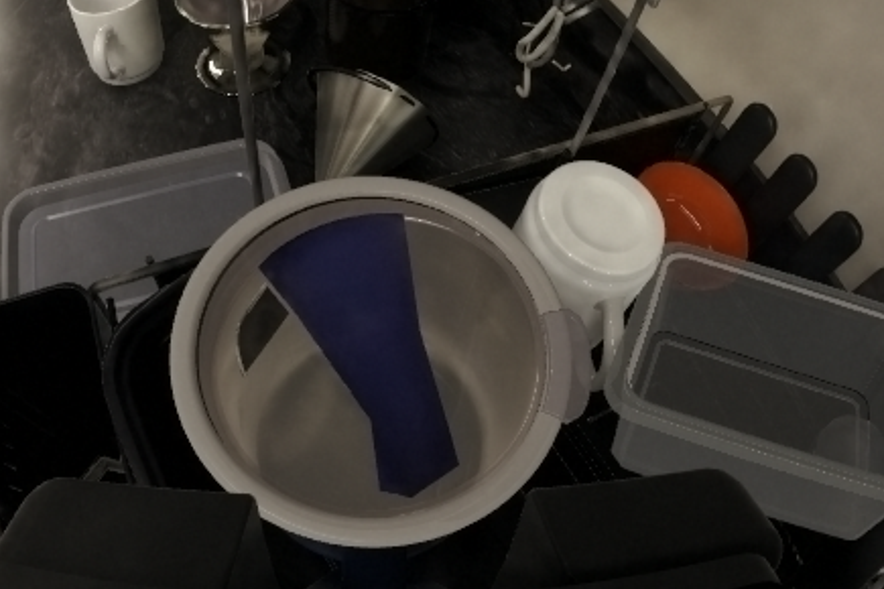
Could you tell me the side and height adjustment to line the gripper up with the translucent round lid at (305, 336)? 15 mm left, 58 mm up
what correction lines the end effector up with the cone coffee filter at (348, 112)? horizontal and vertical 11 mm left, 71 mm up
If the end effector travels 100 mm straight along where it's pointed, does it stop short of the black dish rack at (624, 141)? yep
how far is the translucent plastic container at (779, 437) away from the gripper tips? about 274 mm
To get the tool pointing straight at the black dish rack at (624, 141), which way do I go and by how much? 153 mm right, 70 mm up
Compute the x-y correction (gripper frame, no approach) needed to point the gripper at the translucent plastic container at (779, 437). 232 mm right, 72 mm down
